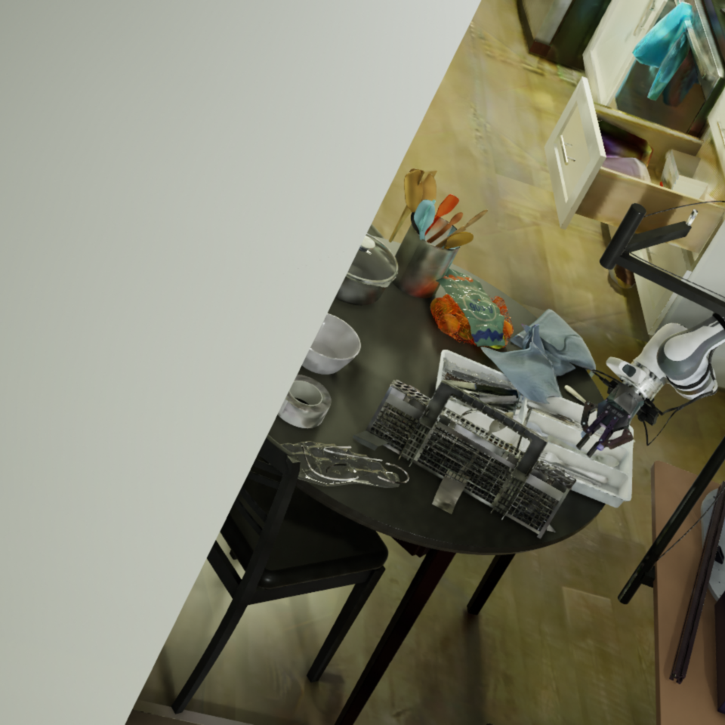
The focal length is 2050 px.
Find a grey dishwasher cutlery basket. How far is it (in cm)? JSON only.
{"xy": [513, 488], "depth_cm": 445.1}
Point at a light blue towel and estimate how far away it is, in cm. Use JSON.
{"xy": [544, 351], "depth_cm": 499.4}
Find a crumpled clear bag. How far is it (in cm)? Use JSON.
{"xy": [311, 458], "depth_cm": 431.5}
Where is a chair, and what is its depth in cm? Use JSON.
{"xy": [301, 559], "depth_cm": 453.7}
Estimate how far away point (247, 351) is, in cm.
327.3
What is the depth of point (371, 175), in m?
3.080
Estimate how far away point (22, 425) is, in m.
3.330
